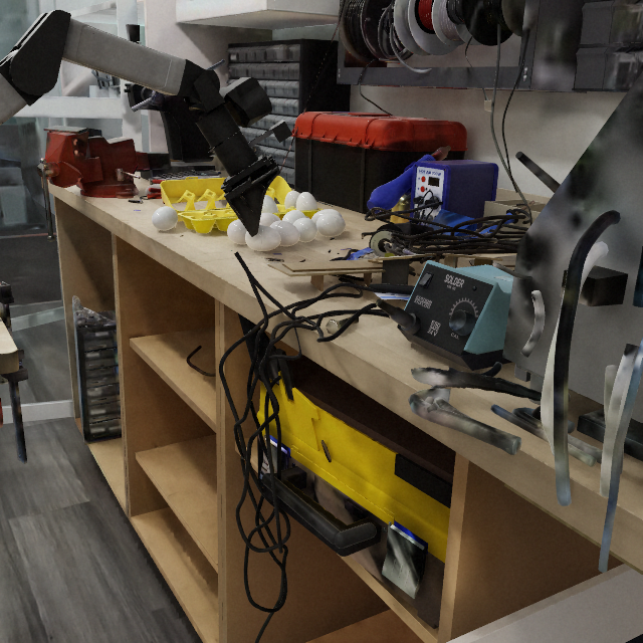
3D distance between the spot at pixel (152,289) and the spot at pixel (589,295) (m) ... 1.35
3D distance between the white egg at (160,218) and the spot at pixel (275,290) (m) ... 0.46
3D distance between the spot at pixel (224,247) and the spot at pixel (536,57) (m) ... 0.66
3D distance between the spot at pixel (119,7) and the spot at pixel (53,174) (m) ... 0.78
